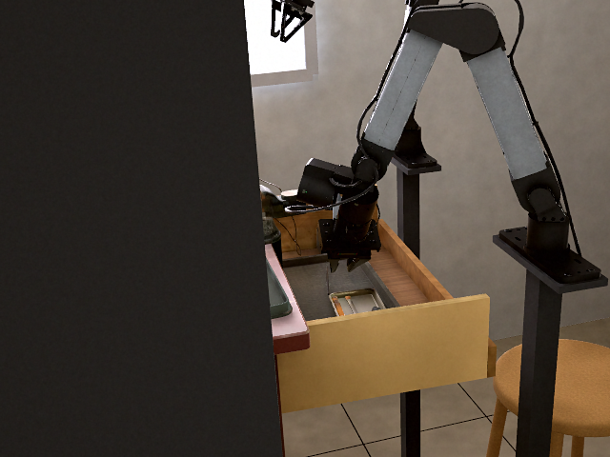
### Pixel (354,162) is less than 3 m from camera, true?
yes

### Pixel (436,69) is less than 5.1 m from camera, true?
yes

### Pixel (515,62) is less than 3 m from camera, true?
yes

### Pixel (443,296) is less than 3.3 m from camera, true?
yes

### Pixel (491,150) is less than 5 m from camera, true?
yes

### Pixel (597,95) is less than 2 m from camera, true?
no

